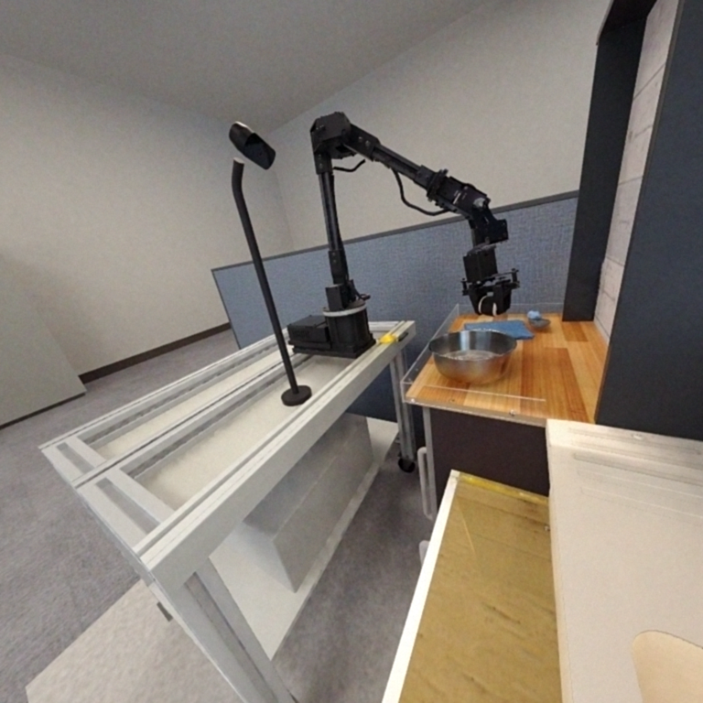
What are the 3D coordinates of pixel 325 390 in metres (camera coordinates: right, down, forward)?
(-0.044, 0.066, 0.439)

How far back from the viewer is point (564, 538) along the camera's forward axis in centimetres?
17.5

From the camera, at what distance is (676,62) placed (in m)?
0.160

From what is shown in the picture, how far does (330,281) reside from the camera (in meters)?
0.926

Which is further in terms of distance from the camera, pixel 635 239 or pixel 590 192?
pixel 590 192

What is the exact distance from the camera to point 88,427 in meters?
0.477

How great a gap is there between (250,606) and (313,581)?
0.395 ft

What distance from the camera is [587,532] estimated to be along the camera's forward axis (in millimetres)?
176

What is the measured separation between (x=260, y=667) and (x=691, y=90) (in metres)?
0.693

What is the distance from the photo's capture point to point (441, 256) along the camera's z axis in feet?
2.307

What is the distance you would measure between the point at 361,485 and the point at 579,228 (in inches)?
28.35

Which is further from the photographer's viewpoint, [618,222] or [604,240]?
[604,240]

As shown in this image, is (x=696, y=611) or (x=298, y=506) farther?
(x=298, y=506)

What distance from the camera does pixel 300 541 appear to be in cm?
49.0

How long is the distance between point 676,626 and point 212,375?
740 mm

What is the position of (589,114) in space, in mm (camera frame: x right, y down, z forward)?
(363, -360, 393)

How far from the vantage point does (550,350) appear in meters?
0.422

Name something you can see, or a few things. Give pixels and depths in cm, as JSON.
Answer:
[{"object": "silver metal bowl", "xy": [454, 352], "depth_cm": 44.6}, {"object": "grey door", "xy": [422, 465], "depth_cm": 45.5}]
